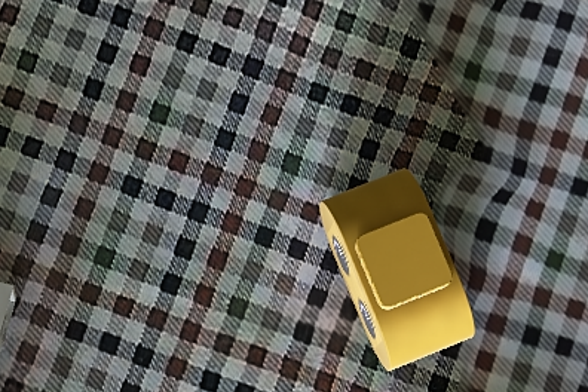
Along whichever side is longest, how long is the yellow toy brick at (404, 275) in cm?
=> 6.4 centimeters
